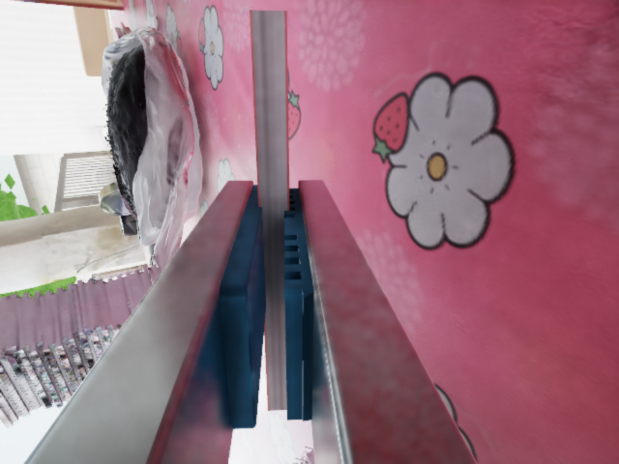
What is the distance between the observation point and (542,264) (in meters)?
0.14

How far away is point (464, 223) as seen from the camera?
6.35 inches

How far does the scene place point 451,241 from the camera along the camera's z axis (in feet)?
0.56

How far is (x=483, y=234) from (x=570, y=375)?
61mm

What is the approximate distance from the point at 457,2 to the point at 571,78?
0.06m

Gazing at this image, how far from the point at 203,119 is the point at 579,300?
43.7 cm

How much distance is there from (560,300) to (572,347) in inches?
0.70

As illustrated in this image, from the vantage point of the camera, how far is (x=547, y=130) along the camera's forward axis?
0.13 metres

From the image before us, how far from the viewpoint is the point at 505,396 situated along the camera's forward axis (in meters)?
0.16

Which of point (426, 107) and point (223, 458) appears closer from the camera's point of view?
point (223, 458)

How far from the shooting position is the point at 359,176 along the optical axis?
218mm

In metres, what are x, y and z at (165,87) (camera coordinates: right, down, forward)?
(-0.177, -0.178, 0.443)

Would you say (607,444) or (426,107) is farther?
(426,107)

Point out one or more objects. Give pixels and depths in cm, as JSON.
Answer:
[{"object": "plastic bag", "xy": [170, 156], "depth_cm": 44.2}]

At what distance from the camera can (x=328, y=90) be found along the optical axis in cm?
22.8

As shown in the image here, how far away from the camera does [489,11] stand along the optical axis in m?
0.14

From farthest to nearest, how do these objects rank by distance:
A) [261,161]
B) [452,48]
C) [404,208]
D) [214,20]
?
[214,20]
[404,208]
[452,48]
[261,161]

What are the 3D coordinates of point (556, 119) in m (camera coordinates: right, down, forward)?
(0.084, -0.038, 0.123)
